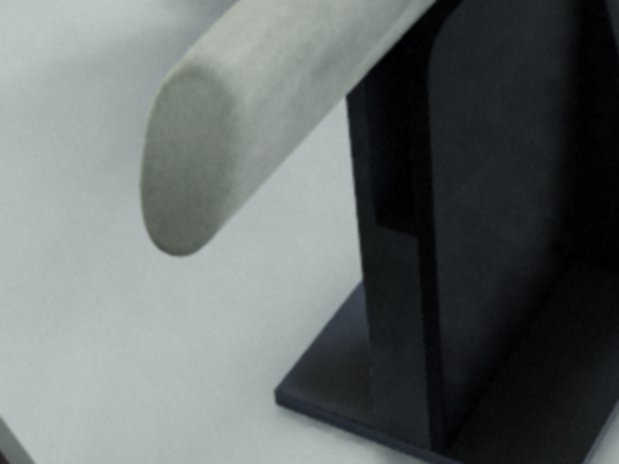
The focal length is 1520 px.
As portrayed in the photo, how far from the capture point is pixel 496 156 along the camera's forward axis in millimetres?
341

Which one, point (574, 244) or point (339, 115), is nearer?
point (574, 244)

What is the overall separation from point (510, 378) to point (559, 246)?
0.040m

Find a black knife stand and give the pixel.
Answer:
(521, 309)

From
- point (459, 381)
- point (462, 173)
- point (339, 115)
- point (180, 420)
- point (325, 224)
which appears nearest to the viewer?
point (462, 173)

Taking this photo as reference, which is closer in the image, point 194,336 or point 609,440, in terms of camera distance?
point 609,440

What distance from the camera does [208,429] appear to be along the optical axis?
1.273 ft

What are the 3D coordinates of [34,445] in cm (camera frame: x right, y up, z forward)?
(-7.0, -5.4, 38.9)

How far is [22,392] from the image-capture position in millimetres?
404

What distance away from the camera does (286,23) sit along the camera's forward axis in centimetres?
25.0

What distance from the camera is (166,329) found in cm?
41.8

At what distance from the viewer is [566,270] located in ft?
1.353

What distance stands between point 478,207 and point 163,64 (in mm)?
203

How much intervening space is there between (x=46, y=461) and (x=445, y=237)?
0.409 feet

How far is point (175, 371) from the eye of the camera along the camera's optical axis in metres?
0.405

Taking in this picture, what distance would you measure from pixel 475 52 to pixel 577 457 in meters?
0.107

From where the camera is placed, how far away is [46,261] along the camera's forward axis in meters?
0.443

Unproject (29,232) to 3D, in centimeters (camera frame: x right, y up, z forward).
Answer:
(-8.4, 0.0, 45.5)
